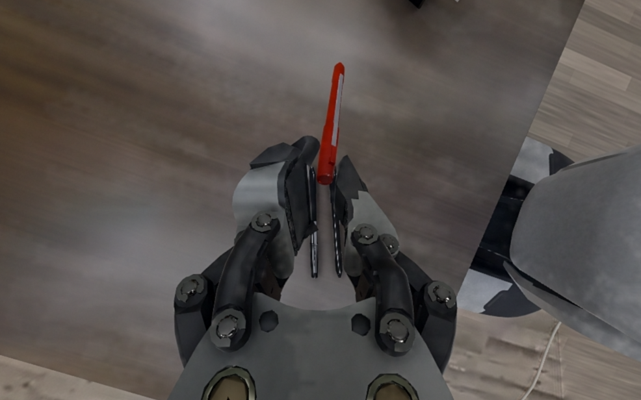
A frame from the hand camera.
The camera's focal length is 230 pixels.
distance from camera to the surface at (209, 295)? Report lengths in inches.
3.1 in.

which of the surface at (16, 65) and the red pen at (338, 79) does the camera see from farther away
The surface at (16, 65).

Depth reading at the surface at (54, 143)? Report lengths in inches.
11.4 in.

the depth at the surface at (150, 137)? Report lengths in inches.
11.5 in.

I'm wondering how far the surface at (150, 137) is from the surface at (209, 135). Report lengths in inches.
2.8 in.

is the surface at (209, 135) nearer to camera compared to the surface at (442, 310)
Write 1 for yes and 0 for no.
0

